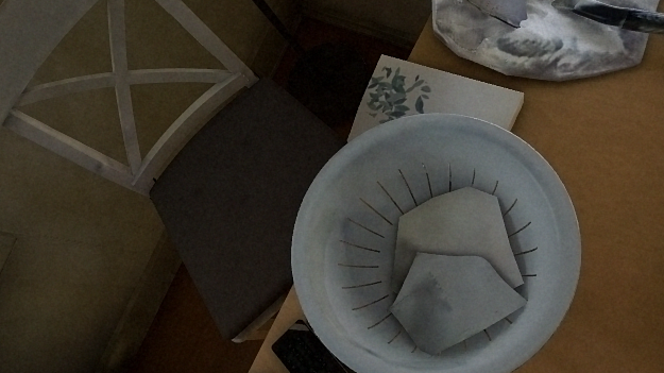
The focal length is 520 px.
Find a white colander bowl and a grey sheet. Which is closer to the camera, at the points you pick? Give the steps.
White colander bowl: pixel (386, 366), depth ~ 49.4 cm
Grey sheet: pixel (454, 243), depth ~ 61.0 cm
Comparison: 49.4 < 61.0
Closer: white colander bowl
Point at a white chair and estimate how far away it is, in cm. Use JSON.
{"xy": [220, 240], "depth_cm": 104.6}
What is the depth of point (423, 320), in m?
0.584
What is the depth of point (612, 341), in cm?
55.9
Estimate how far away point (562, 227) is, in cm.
45.1
